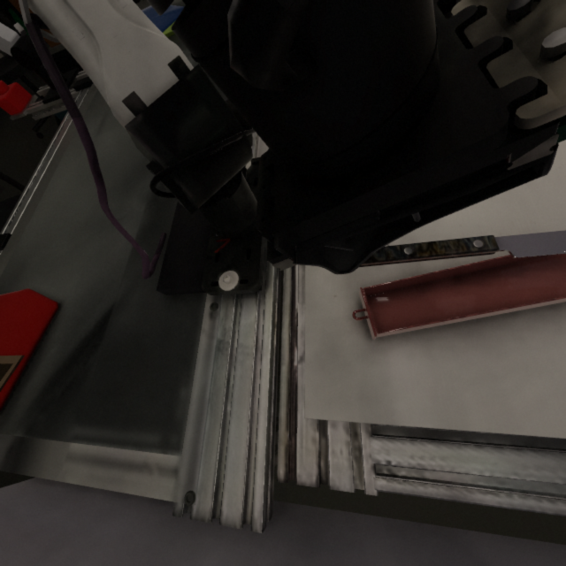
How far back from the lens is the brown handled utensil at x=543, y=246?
0.163 meters
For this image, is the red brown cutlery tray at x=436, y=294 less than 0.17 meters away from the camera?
no
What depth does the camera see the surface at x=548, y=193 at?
0.246 meters
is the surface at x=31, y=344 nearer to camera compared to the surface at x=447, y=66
no
